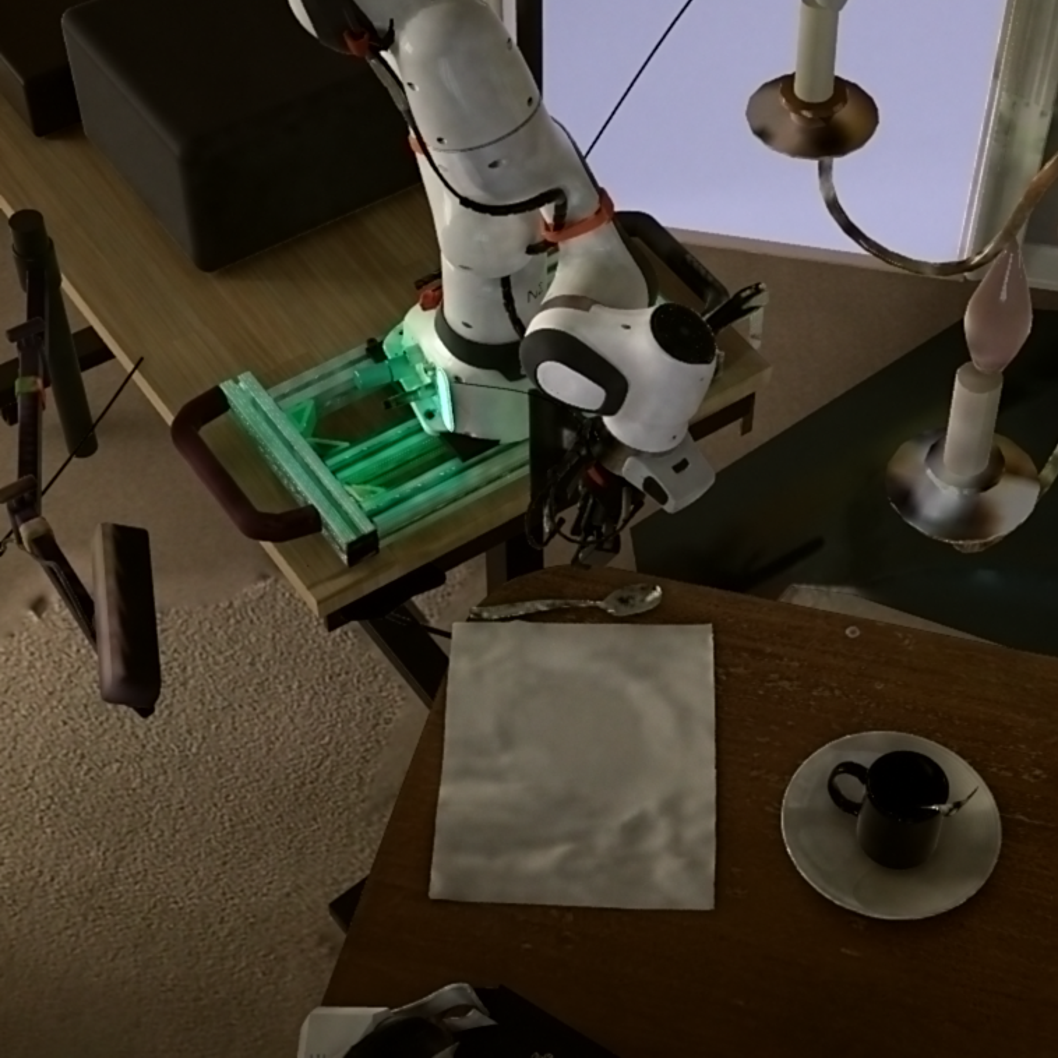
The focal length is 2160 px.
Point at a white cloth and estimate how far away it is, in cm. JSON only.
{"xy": [578, 811], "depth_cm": 218.1}
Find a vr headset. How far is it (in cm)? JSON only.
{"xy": [378, 1025], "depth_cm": 192.0}
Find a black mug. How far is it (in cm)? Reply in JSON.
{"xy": [914, 769], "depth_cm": 214.1}
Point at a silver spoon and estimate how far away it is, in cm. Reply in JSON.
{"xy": [617, 605], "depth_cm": 235.5}
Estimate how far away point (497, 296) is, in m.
2.241
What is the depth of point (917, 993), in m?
2.073
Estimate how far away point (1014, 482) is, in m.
1.187
